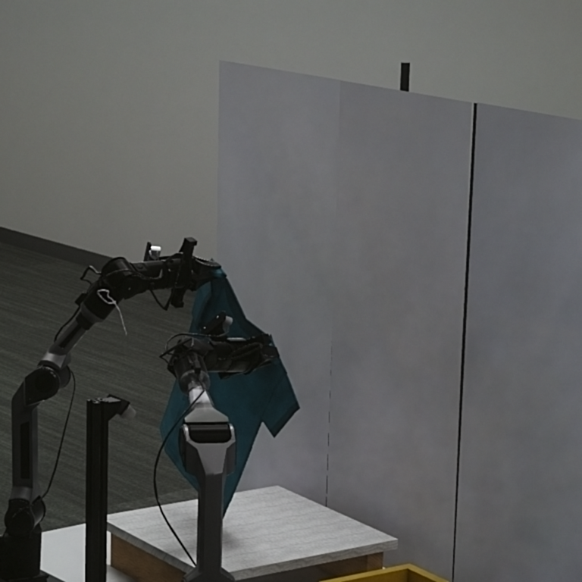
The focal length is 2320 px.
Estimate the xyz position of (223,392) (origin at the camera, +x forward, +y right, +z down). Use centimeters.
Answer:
(464.6, -13.6, 20.5)

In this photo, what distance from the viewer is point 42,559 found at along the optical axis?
481.8cm

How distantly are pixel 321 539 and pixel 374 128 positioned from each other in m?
0.84

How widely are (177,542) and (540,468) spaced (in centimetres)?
74.3

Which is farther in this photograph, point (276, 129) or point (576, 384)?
point (276, 129)

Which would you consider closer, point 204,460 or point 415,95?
point 204,460

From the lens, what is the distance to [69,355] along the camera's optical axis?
4.53m

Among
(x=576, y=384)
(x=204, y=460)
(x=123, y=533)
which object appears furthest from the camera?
(x=123, y=533)

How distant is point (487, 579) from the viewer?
4597 millimetres

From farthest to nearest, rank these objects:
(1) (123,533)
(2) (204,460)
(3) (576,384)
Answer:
(1) (123,533) > (3) (576,384) > (2) (204,460)

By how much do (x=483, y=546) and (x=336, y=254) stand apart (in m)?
0.69

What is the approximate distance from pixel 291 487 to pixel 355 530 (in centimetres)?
36.0

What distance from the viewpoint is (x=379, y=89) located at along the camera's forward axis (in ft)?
15.32

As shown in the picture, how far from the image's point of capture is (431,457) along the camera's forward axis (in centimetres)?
468.3

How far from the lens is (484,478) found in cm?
457.0

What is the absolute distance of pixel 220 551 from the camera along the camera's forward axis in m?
4.09

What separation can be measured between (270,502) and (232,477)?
0.25 m

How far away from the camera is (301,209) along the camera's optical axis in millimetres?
4917

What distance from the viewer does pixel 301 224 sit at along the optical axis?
492.3 cm

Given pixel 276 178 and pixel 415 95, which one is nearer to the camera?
pixel 415 95

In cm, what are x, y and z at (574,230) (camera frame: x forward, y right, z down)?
(430.1, 52.6, -11.2)

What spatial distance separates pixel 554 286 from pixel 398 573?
26.71 inches

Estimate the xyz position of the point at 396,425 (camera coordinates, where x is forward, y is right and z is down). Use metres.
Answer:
(4.756, 0.217, 0.276)
